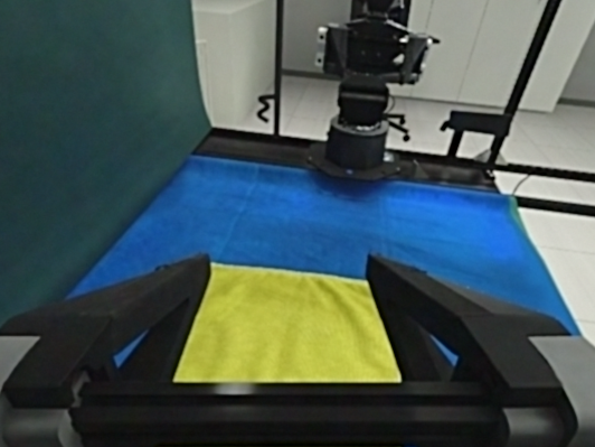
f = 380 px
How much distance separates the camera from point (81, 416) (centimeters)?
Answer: 7.6 centimetres
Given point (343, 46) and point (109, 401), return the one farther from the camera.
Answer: point (343, 46)
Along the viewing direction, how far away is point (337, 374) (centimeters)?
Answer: 44.7 centimetres
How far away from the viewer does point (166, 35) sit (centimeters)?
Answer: 75.3 centimetres
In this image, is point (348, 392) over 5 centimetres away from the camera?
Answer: yes
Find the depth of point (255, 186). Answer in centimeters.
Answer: 80.8 centimetres
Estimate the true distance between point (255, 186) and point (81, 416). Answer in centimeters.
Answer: 74.3 centimetres
